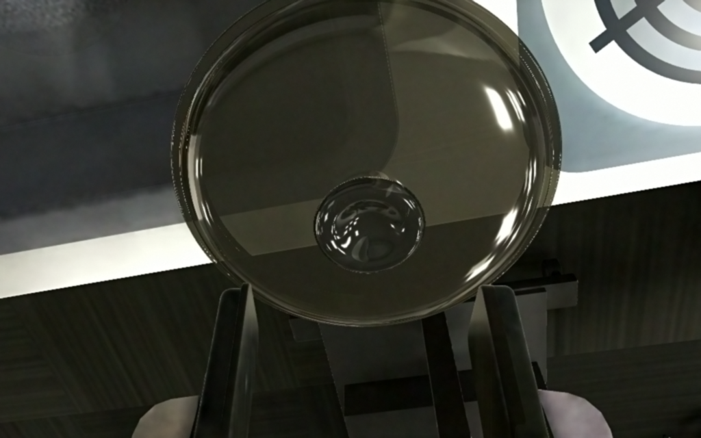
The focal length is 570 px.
[request] Tell me the depth offset from the dark lid at pixel column 288, row 161 to pixel column 313, row 341. (in cm) Roughly is fine. Don't use digits.
[reply] One hundred twenty-three centimetres
[request] State how much farther from the camera pixel column 59, row 22 is than pixel column 129, row 208. (in cm) Roughly is fine. Don't use digits.
[reply] Three centimetres
[request] Tell me the distance from the viewpoint to pixel column 151, row 156. (in cm) Roughly is fine. Don't use digits.
[reply] Twenty centimetres
[request] In this photo, does pixel column 179, row 83 lie less than 33 centimetres from the point the shot was taken from?
[reply] Yep
[request] Estimate the distance between the camera and pixel column 276, row 317. (in cm) Roughly is fine. Don't use digits.
[reply] One hundred thirty-four centimetres
[request] camera to pixel column 20, row 330 distance pls
(in cm) Roughly is fine. Don't use digits.
[reply] One hundred thirty-seven centimetres
[request] I need the actual distance from pixel column 20, row 330 to the dark lid at pixel column 288, row 161, not the on-screen one. (in cm) Roughly is fine. Don't use digits.
[reply] One hundred forty-seven centimetres
